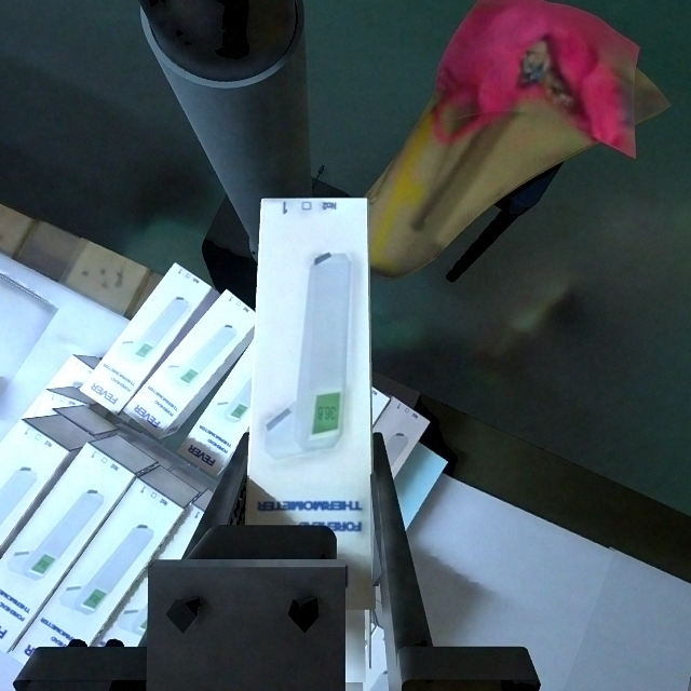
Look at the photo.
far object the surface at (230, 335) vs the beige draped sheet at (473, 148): The beige draped sheet at (473, 148)
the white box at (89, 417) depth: 36.8cm
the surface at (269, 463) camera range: 14.3cm
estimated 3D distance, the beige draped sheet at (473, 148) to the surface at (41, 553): 83.7cm
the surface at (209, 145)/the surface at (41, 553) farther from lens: The surface at (209, 145)
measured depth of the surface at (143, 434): 42.5cm
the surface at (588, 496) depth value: 50.7cm
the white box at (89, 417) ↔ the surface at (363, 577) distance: 33.8cm
